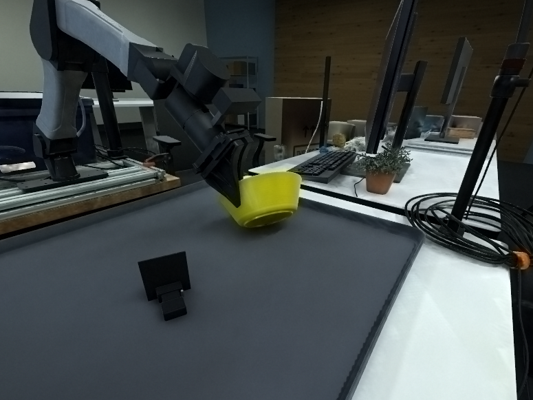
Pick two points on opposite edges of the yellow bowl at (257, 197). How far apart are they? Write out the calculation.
Real size ≈ 15.0 cm
Opposite edges: (226, 208), (299, 190)
Apparent size = √((299 − 226)² + (208 − 190)²) = 75 px
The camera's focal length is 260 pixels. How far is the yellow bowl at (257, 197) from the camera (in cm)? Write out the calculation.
Distance = focal length × real size / apparent size = 260 × 15.0 / 75 = 52.0 cm
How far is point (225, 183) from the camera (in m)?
0.47
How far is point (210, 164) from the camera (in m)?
0.45
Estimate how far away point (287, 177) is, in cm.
48.7
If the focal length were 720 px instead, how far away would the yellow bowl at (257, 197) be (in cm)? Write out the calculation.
Distance = focal length × real size / apparent size = 720 × 15.0 / 75 = 144.0 cm
